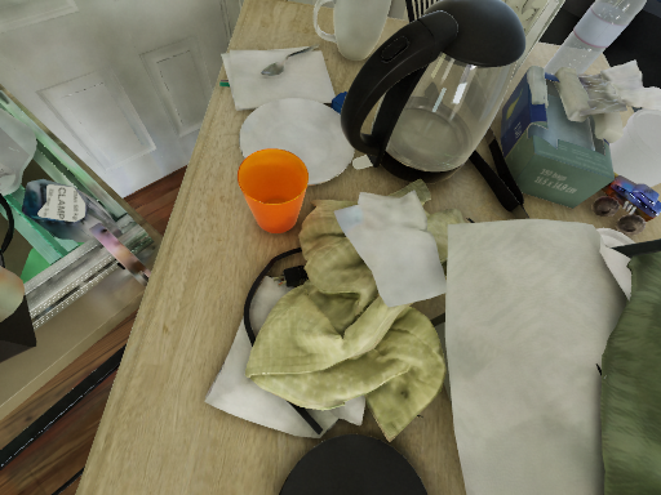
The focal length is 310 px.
Now find how far the green dish cloth near (332, 340) is from the open cardboard box near (544, 177). (in cm)
40 cm
Roughly how far is the glass electric kettle near (443, 106) from the white rectangular sheet near (557, 317) in the actual scene? (in cm)
26 cm
Please tell me the depth of the glass electric kettle near (443, 106) as seen from the camera. (in cm)
35 cm
Tell me the distance from the viewpoint to the open cardboard box near (544, 177). (in cm)
45 cm
How far away does the point at (96, 133) sit from the point where this was shot? (in cm)
114 cm
The dark power cord near (247, 304): less than 23 cm from camera? True or false?
false
If you measured straight from the white napkin near (297, 80) to the point at (26, 222) with a ruler, what would you get? (in cm)
45 cm
In this picture, how far from the camera is the point at (508, 333)? (in cm)
19 cm
